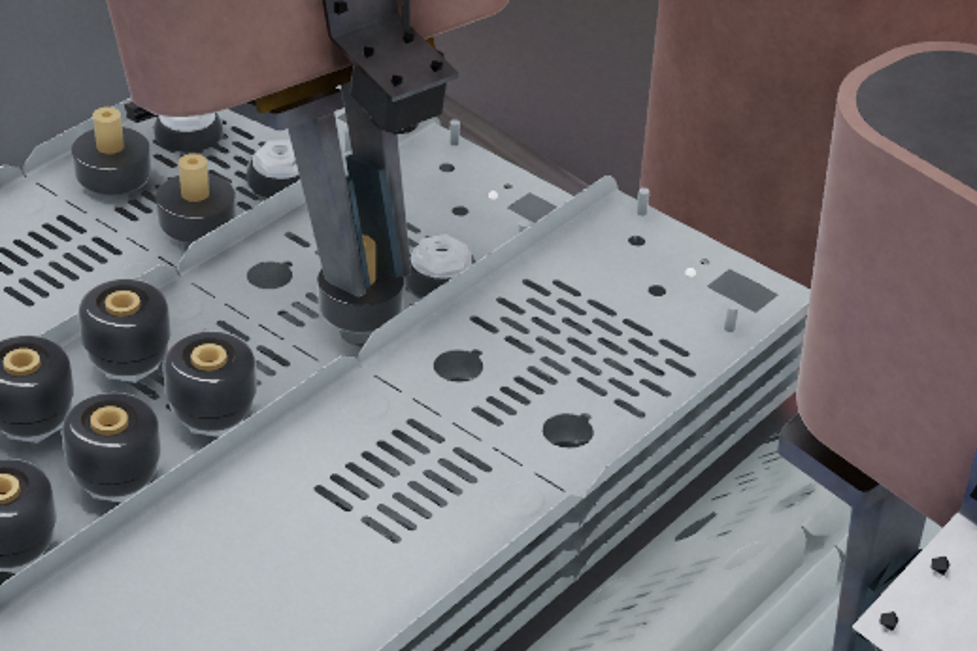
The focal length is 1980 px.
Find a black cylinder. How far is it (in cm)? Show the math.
Position in the image: (140, 331)
Endpoints: (124, 279), (124, 380)
Apparent size = 380 - 279 = 101 px
True size: about 3.6 cm
Distance = focal length * true size / apparent size = 1980 * 3.6 / 101 = 70.6 cm
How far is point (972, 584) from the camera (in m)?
0.402
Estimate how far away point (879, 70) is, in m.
0.406
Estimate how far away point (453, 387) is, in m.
0.692
